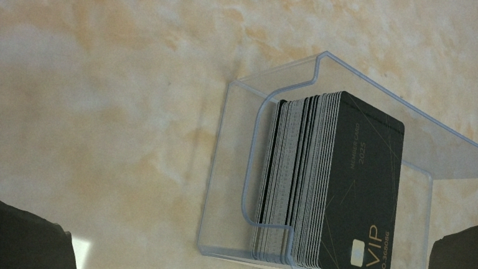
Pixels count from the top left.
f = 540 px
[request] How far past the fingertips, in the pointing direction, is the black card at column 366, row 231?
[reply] 13.4 cm.
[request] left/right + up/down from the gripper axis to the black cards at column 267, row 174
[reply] Right by 1.4 cm / down by 7.5 cm.
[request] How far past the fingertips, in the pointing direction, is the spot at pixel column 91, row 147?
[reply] 12.0 cm.
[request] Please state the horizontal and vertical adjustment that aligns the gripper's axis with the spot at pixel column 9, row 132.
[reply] Left by 9.1 cm / down by 2.6 cm.
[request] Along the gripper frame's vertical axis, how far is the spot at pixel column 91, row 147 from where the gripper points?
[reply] Down by 4.1 cm.
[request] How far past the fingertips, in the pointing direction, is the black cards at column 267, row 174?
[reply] 16.1 cm.
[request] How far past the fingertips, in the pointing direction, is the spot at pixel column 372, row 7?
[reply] 28.4 cm.
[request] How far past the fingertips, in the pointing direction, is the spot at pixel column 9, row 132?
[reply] 10.4 cm.
